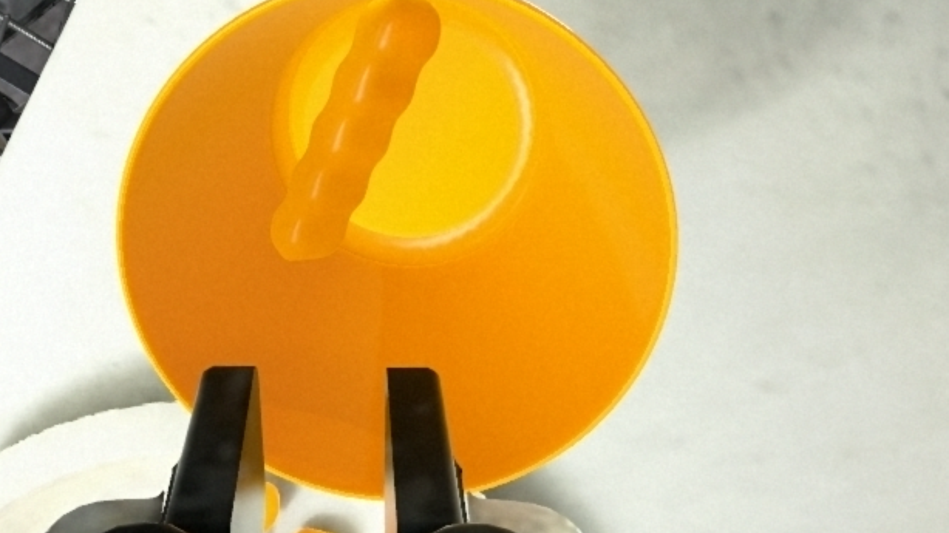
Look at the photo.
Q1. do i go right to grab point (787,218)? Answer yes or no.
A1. yes

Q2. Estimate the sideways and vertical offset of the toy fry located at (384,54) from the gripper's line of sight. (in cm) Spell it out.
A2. one centimetre to the right, then three centimetres up

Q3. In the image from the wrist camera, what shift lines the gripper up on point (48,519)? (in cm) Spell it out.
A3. seven centimetres to the left, then eight centimetres down

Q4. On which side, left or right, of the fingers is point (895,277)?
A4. right

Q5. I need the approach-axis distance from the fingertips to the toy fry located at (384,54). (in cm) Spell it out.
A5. six centimetres

